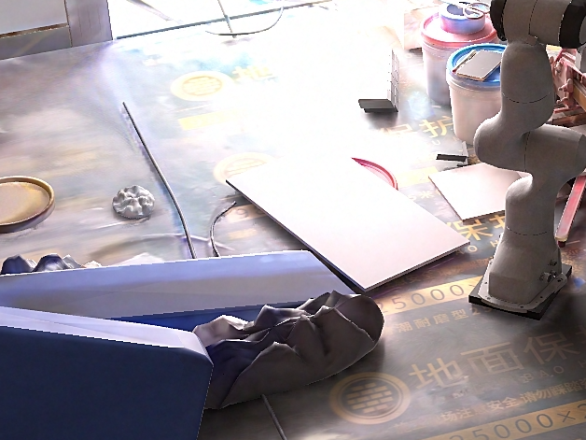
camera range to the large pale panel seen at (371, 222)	12.8 ft
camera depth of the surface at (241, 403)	11.1 ft
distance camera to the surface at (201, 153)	14.0 ft
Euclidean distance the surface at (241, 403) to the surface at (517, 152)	2.6 ft
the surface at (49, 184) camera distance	13.7 ft
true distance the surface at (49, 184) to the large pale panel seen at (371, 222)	2.9 ft
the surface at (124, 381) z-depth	10.5 ft
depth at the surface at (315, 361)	11.2 ft
